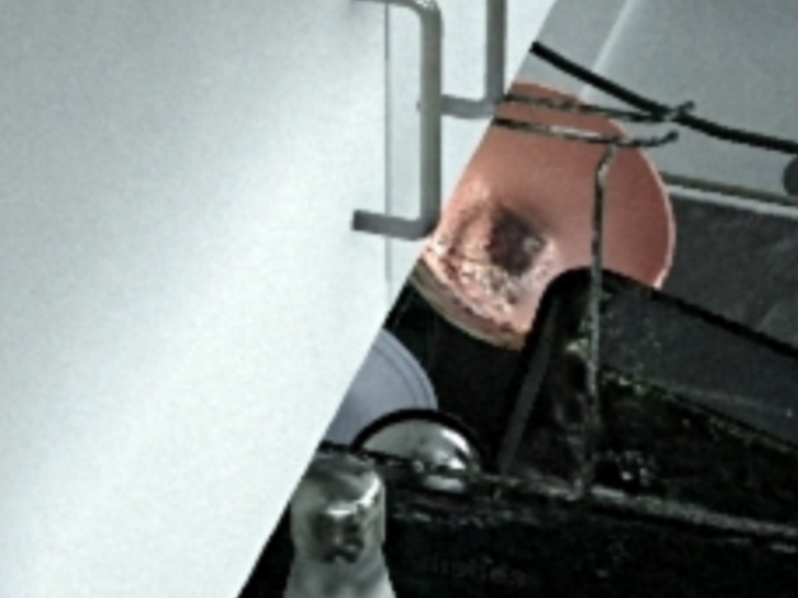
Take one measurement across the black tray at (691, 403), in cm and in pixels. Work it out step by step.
Real size ~ 8.2 cm
Opposite edges: (747, 517), (779, 339)
Size in the image = sqrt((779 - 747)**2 + (517 - 339)**2) = 181 px
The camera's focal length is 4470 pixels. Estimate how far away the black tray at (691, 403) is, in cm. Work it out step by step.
Depth = focal length * real size / size in the image = 4470 * 8.2 / 181 = 202.5 cm
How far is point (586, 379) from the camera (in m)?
2.027
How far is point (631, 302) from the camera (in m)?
2.045
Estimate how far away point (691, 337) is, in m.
2.037
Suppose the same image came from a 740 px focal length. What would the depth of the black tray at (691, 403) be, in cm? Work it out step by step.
Depth = focal length * real size / size in the image = 740 * 8.2 / 181 = 33.5 cm
